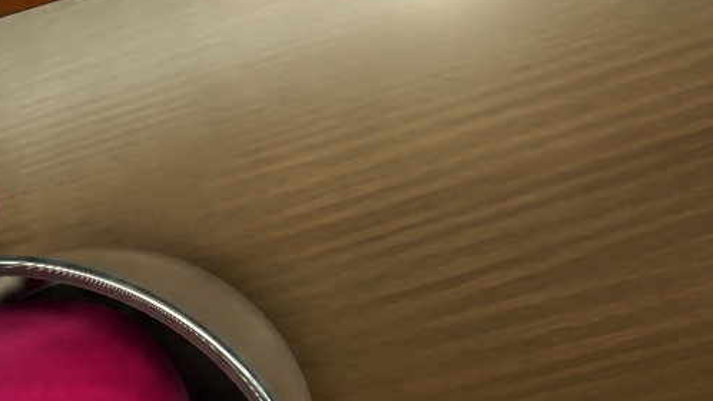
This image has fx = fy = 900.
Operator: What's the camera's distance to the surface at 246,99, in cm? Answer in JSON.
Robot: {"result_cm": 19.6}
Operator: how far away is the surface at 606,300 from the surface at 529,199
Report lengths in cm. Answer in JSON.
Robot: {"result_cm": 2.8}
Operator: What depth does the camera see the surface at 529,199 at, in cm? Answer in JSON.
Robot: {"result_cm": 19.8}
